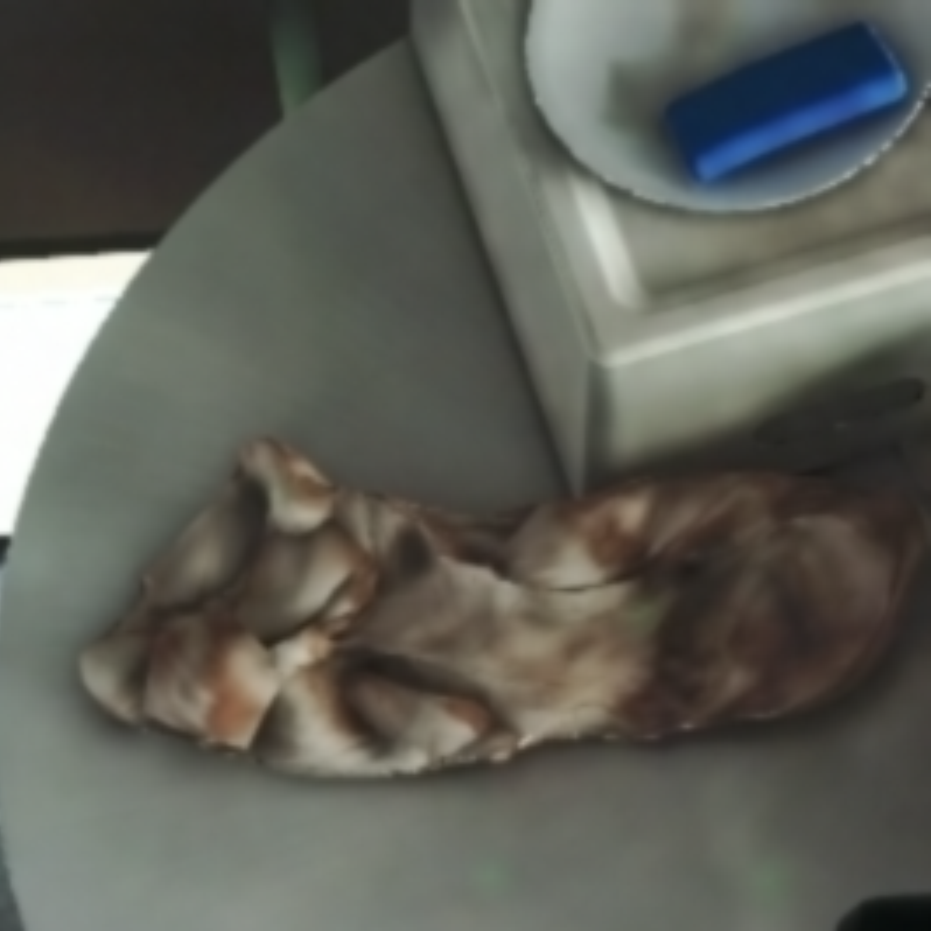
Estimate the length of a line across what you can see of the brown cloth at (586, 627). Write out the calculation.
Real span: about 41.5 cm
Edges: (140, 597), (888, 648)
Span in pixels = sqrt((888 - 140)^2 + (648 - 597)^2) = 750 px
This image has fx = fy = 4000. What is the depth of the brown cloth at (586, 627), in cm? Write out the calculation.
Depth = focal length * real span / span in pixels = 4000 * 41.5 / 750 = 221.3 cm
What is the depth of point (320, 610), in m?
2.228
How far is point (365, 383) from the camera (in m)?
2.333
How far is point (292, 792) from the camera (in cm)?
222.2
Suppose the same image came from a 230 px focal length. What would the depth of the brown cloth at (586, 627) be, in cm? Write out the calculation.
Depth = focal length * real span / span in pixels = 230 * 41.5 / 750 = 12.7 cm
